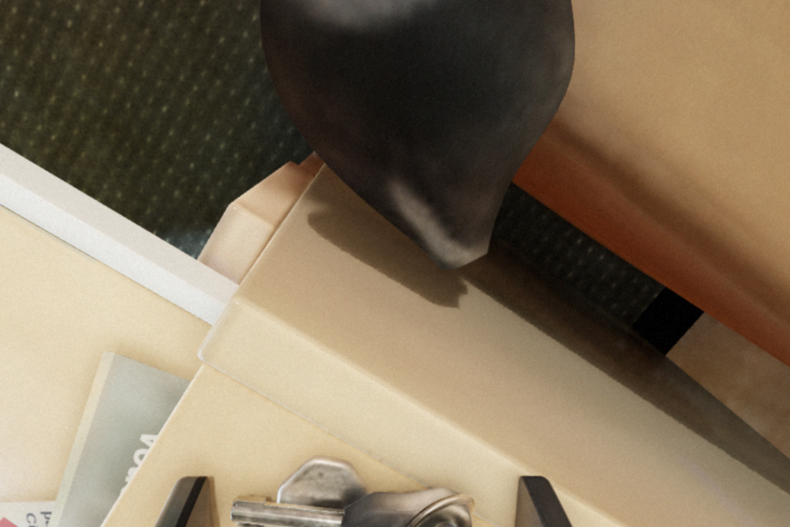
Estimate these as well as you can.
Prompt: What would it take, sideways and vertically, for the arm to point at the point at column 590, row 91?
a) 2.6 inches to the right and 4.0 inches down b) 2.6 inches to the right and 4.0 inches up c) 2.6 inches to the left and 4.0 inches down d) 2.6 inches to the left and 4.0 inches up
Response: b

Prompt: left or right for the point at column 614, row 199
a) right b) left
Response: a

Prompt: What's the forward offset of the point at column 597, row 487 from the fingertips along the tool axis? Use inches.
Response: 0.2 inches.

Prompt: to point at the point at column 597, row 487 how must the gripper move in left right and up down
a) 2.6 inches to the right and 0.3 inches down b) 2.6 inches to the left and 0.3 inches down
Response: a

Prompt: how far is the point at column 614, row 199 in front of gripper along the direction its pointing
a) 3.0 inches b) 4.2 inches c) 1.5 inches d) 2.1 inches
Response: a

